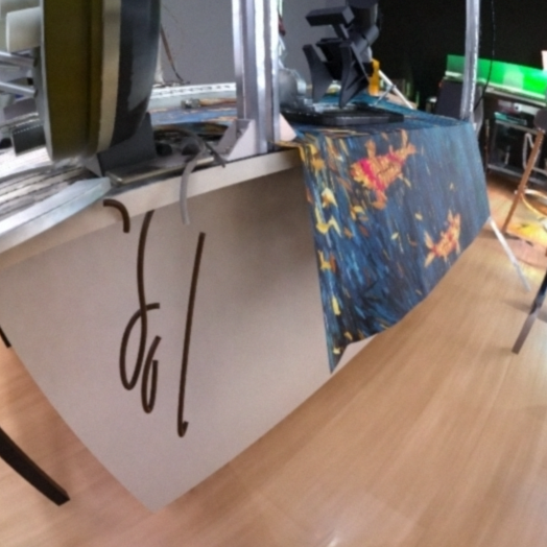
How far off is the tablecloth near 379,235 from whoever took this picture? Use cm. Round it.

roughly 43 cm

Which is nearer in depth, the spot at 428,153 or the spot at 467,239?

the spot at 428,153

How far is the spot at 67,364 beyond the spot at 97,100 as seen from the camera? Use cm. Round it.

roughly 13 cm

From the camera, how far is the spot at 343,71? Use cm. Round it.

roughly 52 cm

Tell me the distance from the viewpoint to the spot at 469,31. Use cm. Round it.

roughly 63 cm

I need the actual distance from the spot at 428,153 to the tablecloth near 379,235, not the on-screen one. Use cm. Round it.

roughly 24 cm

